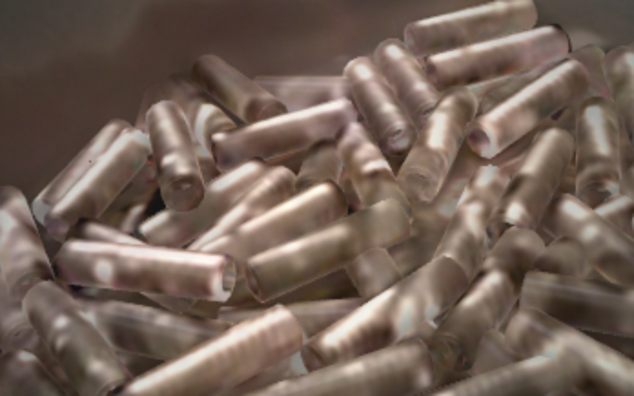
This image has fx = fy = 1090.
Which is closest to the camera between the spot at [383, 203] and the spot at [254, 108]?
the spot at [383, 203]

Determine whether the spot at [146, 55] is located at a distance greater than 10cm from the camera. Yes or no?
yes

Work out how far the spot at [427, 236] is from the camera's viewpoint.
about 21.1cm

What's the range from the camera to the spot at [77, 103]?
about 25.3cm

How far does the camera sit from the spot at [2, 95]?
about 24.2cm

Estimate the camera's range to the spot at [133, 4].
about 27.0cm

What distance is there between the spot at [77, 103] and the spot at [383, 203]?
about 8.7cm

